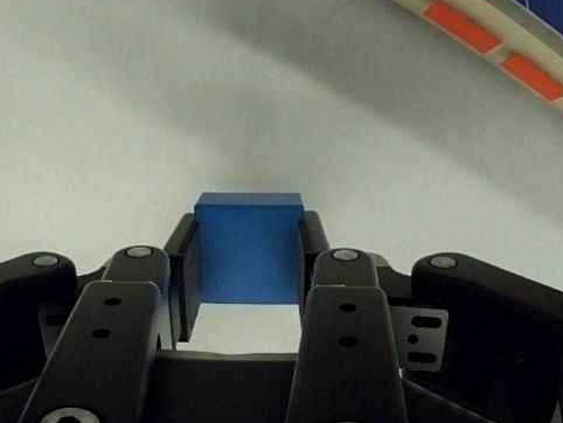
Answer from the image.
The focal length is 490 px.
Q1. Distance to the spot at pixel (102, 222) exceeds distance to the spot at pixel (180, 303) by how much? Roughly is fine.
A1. 3 in

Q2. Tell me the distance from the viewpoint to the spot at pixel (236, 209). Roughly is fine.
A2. 5 in

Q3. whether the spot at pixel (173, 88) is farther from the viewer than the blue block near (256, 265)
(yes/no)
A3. yes

